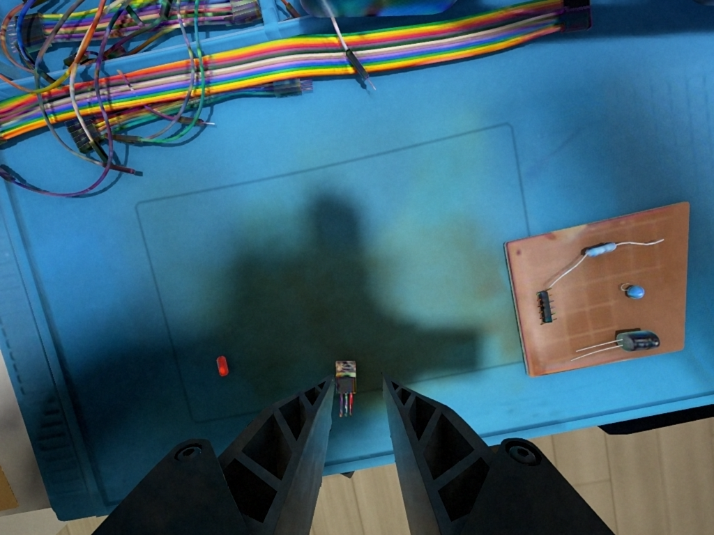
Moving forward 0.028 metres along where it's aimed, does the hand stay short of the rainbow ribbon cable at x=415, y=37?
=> no
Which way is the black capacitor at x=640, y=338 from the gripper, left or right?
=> right
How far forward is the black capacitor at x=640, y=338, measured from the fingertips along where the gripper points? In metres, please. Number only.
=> 0.009
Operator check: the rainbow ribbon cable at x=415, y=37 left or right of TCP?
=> right
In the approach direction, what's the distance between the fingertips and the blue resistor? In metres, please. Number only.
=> 0.012
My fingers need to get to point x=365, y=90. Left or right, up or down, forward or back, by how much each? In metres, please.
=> right 0.003, then up 0.140, then forward 0.020
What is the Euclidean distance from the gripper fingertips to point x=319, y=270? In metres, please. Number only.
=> 0.060
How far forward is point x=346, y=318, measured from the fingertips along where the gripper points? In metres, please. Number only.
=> 0.021
